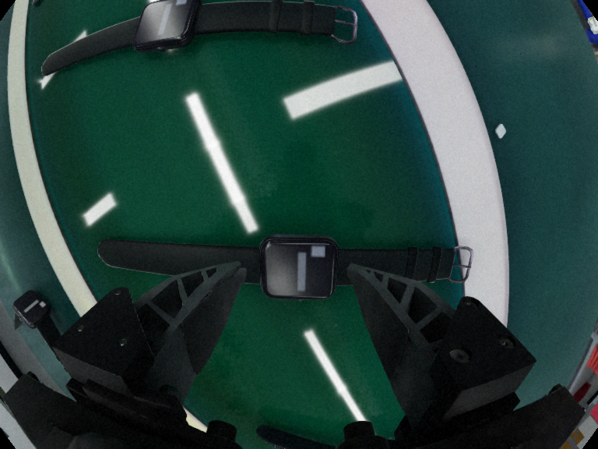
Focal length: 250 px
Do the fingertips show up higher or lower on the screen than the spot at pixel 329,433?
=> higher
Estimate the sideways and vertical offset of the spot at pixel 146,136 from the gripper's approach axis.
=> 88 millimetres left / 73 millimetres up
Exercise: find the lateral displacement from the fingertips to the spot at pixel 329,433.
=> 32 millimetres right
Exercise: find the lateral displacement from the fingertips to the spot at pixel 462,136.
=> 95 millimetres right
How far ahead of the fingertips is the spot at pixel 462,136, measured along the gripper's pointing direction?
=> 13 millimetres
